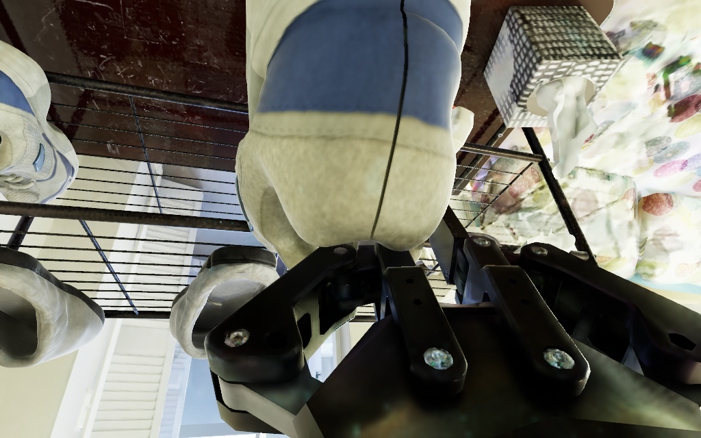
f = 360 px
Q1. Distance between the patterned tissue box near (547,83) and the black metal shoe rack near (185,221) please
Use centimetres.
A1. 47.3

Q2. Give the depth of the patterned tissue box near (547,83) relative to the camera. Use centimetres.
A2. 47.4

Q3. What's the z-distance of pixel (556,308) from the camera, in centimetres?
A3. 12.7

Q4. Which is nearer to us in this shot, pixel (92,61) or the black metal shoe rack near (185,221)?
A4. black metal shoe rack near (185,221)

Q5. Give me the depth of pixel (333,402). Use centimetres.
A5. 7.4

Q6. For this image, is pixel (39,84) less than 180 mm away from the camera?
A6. No

